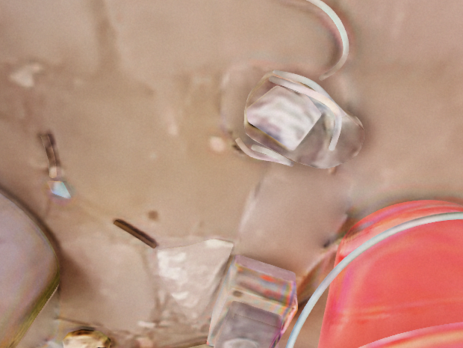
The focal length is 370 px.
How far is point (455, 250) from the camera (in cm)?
18.9
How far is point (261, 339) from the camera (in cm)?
25.7
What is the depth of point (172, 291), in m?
0.315
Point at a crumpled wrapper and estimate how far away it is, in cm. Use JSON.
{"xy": [202, 275], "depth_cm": 30.1}
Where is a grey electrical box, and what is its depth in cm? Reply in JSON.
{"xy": [257, 331], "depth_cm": 25.2}
